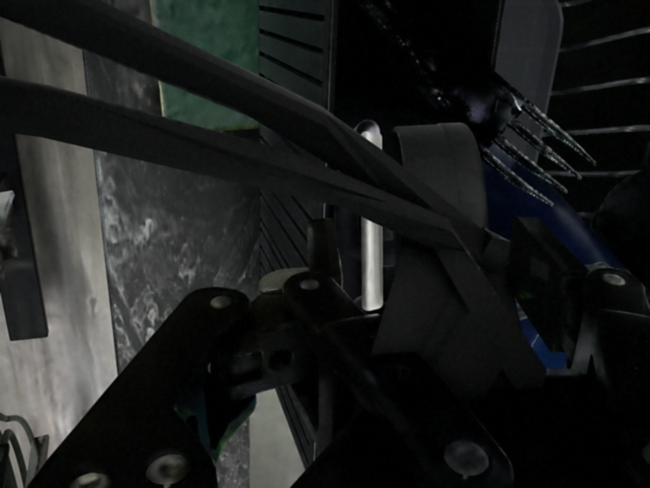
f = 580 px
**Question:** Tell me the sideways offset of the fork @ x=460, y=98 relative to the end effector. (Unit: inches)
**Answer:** Right: 0.8 in

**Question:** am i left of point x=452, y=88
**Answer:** Yes

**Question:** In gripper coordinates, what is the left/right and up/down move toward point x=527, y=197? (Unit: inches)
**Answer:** Right: 2.6 in, then down: 0.7 in

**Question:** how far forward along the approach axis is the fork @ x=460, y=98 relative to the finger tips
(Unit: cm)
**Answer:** Around 4.5 cm

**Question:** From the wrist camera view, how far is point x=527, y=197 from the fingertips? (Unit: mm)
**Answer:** Around 108 mm

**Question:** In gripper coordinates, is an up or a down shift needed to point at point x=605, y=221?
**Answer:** Down

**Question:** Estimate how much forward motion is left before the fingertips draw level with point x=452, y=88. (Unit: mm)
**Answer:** Around 49 mm

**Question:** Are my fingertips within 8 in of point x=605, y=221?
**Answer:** Yes

